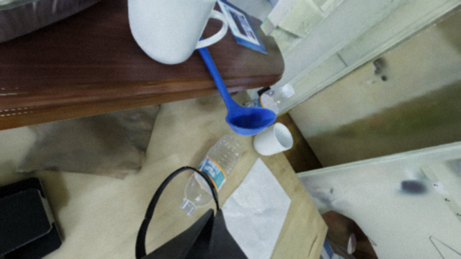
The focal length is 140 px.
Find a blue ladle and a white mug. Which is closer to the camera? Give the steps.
Blue ladle: at (252, 119), depth ≈ 25.5 cm
White mug: at (152, 23), depth ≈ 14.1 cm
Comparison: 14.1 < 25.5
Closer to the camera: white mug
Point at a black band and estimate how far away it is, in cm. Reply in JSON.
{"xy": [141, 242], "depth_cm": 8.6}
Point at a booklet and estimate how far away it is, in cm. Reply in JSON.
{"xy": [251, 39], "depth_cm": 39.5}
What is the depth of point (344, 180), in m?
1.488
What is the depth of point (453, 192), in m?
1.021
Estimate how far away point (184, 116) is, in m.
0.360
